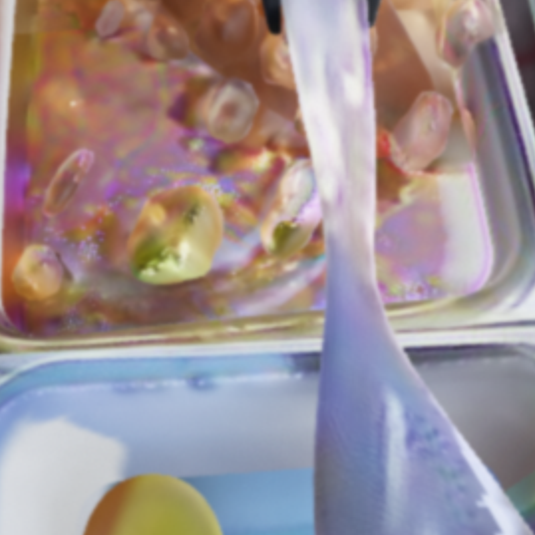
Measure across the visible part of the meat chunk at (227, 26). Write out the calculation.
Actual size ≈ 2.9 cm
Edge pixels: (202, 4), (250, 46)
Size in pixels = √((250 - 202)² + (46 - 4)²) = 64 px
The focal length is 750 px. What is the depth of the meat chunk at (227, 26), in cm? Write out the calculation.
Distance from the camera = focal length · actual size / size in pixels = 750 · 2.9 / 64 = 34.0 cm
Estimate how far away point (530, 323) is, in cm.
29.8
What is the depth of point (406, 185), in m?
0.35
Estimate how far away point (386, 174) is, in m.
0.35
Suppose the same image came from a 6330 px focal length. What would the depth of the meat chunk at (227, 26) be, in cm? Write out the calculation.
Distance from the camera = focal length · actual size / size in pixels = 6330 · 2.9 / 64 = 286.8 cm
